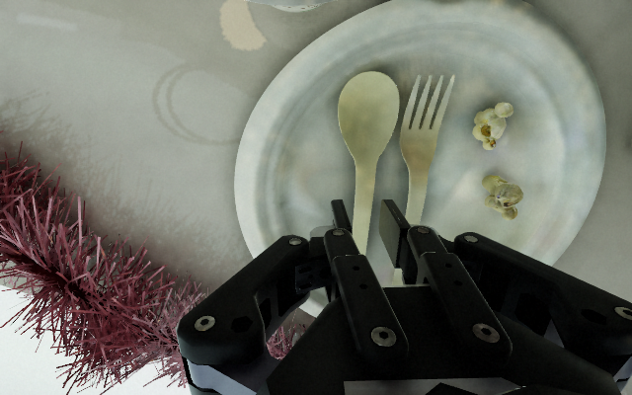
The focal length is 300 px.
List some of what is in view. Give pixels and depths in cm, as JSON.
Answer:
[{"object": "cream spoon", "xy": [369, 138], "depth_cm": 18.1}, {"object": "popcorn", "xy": [483, 130], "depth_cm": 17.5}, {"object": "cream fork", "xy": [422, 146], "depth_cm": 18.6}]

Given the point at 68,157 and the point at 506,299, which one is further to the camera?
the point at 68,157

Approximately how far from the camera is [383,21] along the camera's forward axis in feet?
0.474

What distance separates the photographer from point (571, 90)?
162 millimetres

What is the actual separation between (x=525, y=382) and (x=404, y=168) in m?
0.141

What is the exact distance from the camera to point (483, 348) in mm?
69

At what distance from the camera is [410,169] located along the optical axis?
18.4 cm

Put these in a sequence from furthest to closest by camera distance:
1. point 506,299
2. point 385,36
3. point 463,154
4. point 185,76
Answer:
1. point 463,154
2. point 185,76
3. point 385,36
4. point 506,299

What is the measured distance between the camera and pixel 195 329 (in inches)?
3.12

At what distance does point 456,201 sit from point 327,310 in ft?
0.492

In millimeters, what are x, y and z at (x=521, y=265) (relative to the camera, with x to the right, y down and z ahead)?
(72, 24, 105)

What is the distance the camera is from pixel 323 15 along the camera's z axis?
0.160m

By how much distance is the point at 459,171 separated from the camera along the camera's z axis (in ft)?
0.645

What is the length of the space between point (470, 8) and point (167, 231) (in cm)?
22.0

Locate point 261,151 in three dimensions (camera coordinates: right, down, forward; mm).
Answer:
(-31, -26, 167)

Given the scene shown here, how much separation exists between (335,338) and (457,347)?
3.0 cm

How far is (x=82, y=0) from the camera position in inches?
6.08

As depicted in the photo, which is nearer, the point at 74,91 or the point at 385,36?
the point at 385,36
